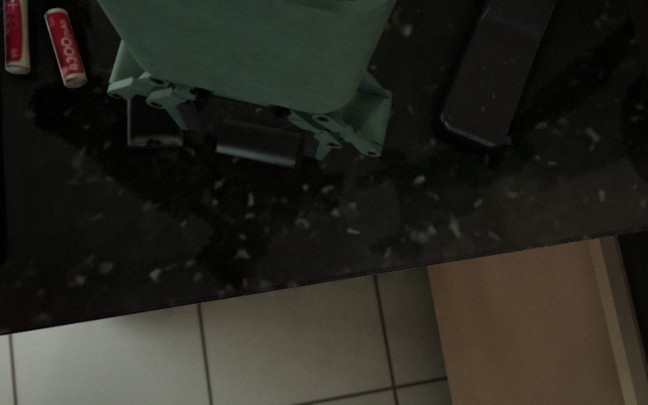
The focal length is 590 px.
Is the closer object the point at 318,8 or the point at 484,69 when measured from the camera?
the point at 318,8

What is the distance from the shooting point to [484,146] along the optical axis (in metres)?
0.397

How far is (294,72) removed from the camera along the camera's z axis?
203mm

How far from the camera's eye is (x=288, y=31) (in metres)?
0.172

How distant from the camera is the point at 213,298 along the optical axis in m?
0.377

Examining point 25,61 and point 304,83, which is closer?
point 304,83

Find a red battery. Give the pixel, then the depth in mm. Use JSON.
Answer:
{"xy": [67, 56], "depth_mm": 379}

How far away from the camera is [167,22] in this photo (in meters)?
0.184

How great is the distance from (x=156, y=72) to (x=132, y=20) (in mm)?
48

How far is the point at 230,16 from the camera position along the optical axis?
0.560ft

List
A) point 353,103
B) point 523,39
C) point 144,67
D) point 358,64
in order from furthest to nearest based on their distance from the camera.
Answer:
point 523,39, point 353,103, point 144,67, point 358,64

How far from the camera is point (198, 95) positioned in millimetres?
256

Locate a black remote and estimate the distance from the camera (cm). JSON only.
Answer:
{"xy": [483, 92], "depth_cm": 40.0}

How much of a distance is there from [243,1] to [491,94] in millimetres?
277

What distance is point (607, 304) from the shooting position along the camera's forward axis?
0.656 meters

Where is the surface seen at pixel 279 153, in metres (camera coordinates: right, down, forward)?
(-0.029, -0.032, 0.392)

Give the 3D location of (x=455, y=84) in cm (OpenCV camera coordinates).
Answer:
(8.9, -7.9, 40.0)

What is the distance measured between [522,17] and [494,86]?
0.051 m

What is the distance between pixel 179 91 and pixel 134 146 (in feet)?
0.433
